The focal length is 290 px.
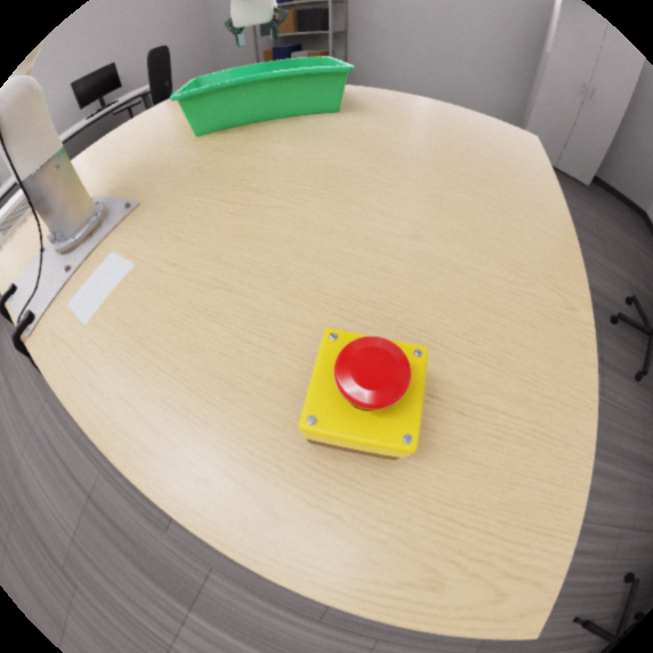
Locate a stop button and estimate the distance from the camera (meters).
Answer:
(349,395), 0.134 meters

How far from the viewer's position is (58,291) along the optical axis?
298mm

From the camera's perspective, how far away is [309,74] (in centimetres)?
45.4

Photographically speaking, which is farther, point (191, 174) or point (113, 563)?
point (113, 563)

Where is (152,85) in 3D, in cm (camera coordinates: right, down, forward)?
(-140.5, -194.0, 142.3)

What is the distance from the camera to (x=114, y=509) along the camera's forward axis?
731 millimetres

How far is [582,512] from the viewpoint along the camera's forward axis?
0.472 feet

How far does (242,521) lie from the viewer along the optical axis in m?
0.17

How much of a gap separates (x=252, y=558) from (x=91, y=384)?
23.1 cm

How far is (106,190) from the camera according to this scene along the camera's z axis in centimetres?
45.1

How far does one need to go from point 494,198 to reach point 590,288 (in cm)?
157.9

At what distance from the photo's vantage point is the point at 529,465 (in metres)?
0.18

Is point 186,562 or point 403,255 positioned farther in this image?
point 186,562

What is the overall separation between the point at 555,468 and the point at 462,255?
0.797 ft

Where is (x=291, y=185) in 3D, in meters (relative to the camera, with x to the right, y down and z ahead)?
(-0.050, -0.201, 0.374)

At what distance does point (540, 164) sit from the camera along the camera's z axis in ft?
1.53

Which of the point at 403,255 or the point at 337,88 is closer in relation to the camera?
the point at 403,255

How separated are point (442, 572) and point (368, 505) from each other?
8.2cm

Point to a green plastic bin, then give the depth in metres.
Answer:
[244, 93], 0.464 metres
